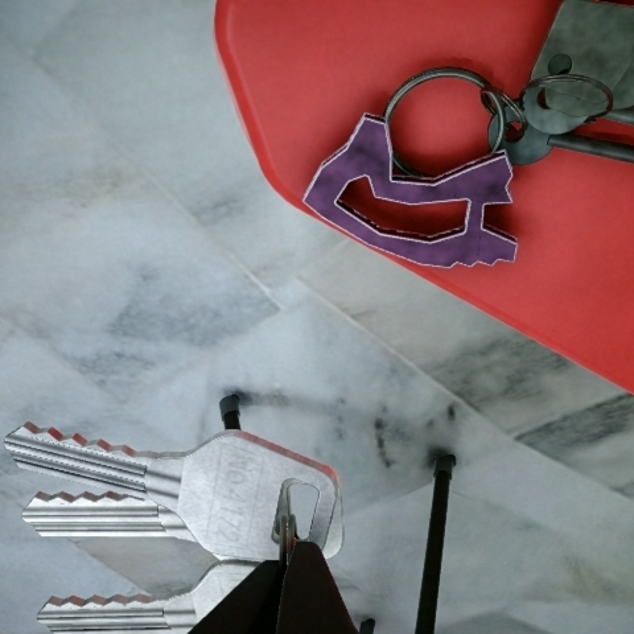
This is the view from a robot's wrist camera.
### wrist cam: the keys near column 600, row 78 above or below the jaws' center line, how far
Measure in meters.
up by 0.071

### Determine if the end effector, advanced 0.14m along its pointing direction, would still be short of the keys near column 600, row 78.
nope

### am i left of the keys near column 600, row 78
yep

